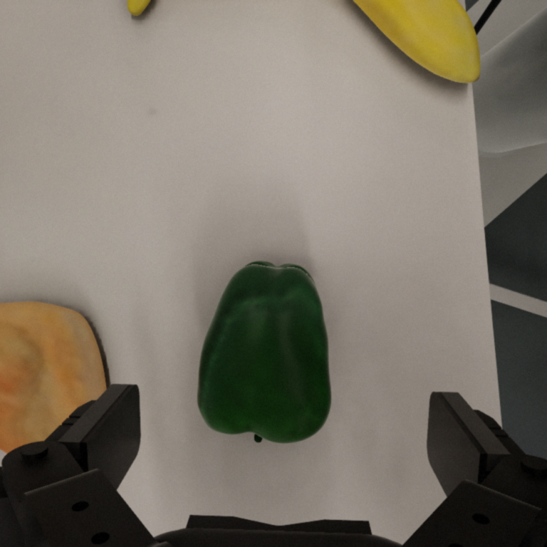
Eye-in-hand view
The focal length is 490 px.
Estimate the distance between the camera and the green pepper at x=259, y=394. The green pepper at x=259, y=394 sits about 0.244 meters away.
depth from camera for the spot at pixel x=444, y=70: 0.255 meters.
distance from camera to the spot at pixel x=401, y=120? Close to 0.281 meters.
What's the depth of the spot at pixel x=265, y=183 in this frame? Close to 0.290 meters.
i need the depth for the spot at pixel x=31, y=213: The camera is 0.298 meters from the spot at pixel x=31, y=213.
